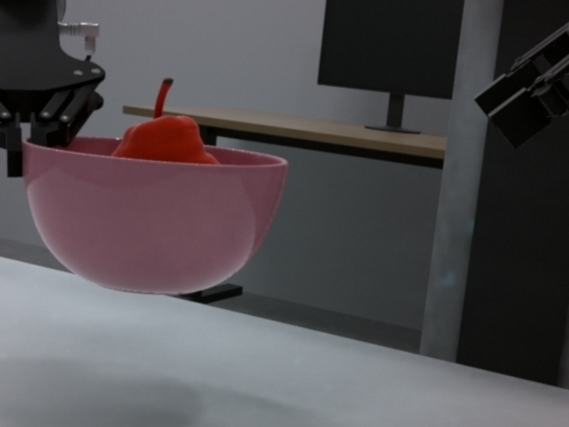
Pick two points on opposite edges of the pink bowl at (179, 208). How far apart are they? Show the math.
True size ≈ 12.5 cm
Edge pixels: (29, 206), (269, 228)
Apparent size = √((269 − 29)² + (228 − 206)²) = 241 px
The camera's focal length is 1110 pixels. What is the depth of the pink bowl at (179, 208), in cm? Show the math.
Depth = focal length × true size / apparent size = 1110 × 12.5 / 241 = 57.6 cm
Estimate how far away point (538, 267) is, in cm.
94.6
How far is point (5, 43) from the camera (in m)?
0.632
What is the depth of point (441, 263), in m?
0.991
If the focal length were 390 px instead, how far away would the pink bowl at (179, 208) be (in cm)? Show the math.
Depth = focal length × true size / apparent size = 390 × 12.5 / 241 = 20.2 cm
